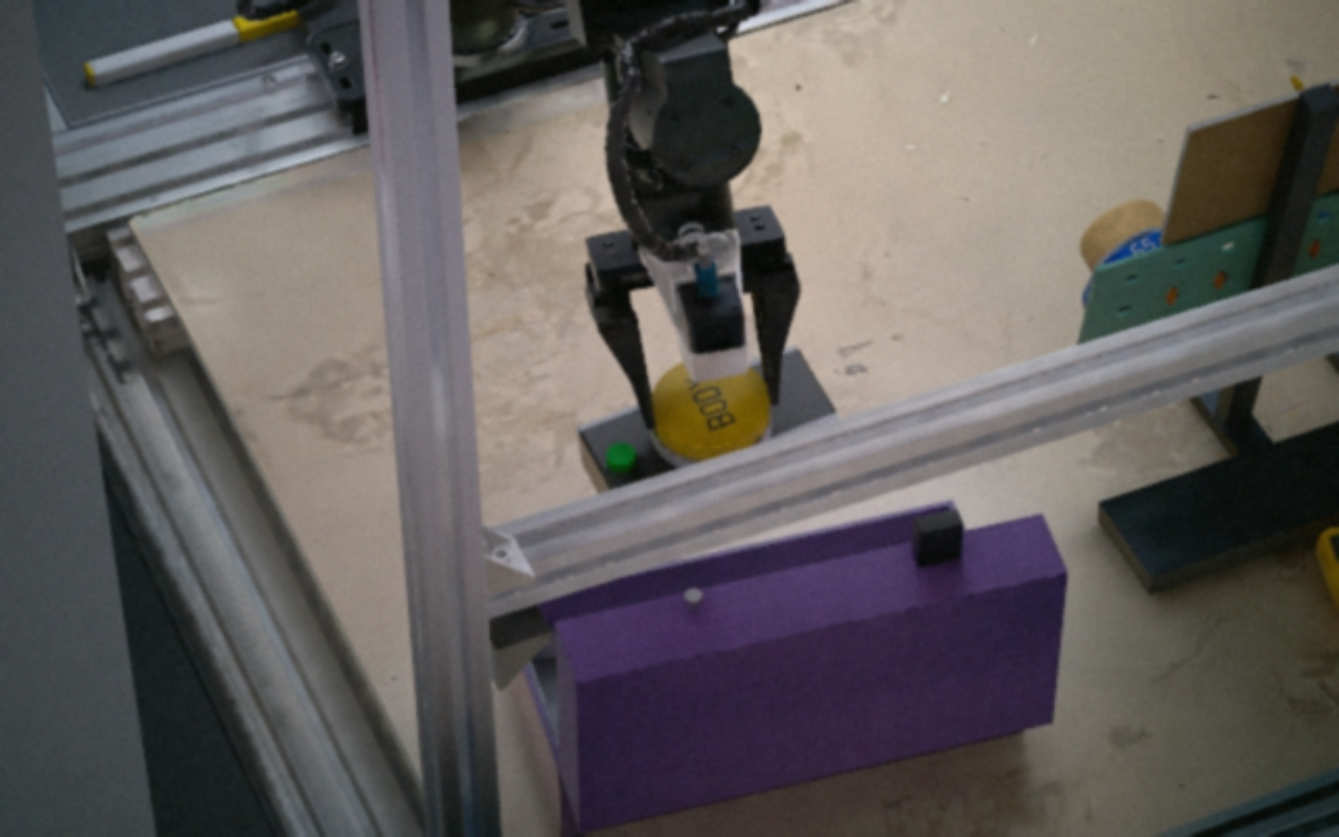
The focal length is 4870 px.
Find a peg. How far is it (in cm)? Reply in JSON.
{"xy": [1137, 216], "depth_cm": 276.5}
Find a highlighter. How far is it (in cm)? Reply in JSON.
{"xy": [224, 38], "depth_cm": 311.2}
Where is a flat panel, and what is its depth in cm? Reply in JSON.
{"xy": [1254, 137], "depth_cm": 261.5}
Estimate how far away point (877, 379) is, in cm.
289.1
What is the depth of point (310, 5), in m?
3.125
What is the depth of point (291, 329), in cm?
293.4
